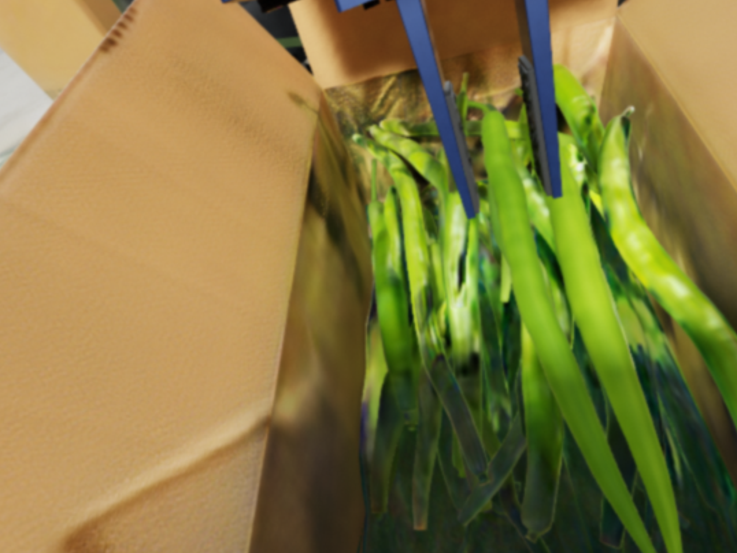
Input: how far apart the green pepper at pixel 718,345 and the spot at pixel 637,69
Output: ~15.2 centimetres
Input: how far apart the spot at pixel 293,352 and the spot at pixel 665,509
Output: ~13.3 centimetres
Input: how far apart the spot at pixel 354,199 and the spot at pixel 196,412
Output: ~20.8 centimetres
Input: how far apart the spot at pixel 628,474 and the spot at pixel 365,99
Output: ~24.7 centimetres
